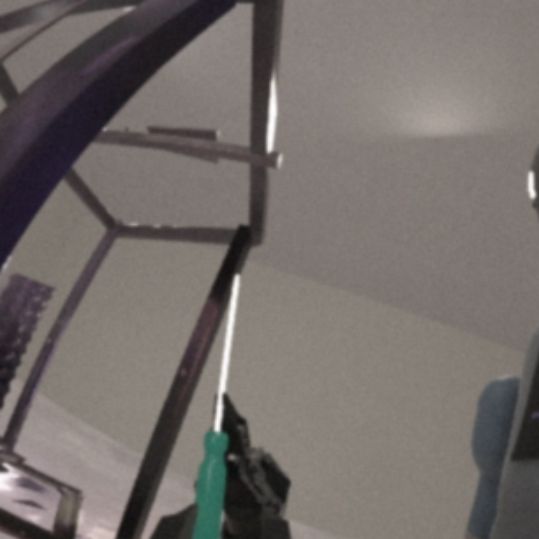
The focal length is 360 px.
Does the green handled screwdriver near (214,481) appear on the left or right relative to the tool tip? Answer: left
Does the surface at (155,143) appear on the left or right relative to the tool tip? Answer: left
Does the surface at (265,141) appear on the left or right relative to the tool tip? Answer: right
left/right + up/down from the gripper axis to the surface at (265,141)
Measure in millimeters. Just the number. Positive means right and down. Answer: [23, -298]
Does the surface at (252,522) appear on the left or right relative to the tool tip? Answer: right
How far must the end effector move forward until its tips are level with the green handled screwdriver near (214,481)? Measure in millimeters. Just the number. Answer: 60
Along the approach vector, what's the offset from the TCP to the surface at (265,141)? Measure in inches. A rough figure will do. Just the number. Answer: 5
